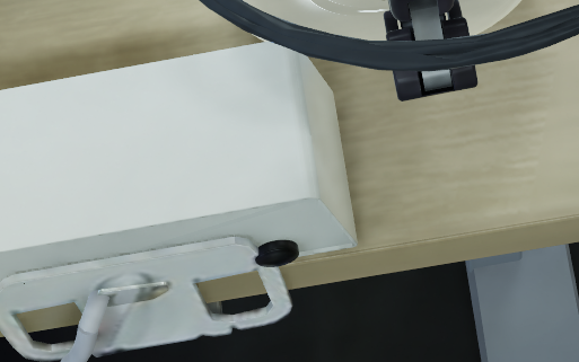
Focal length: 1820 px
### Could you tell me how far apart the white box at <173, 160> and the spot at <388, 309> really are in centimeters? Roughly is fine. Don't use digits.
eighty-four centimetres

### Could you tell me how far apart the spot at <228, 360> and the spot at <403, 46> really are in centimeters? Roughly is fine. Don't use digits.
one hundred nine centimetres

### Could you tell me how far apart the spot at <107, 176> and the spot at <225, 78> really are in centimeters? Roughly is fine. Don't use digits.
six centimetres

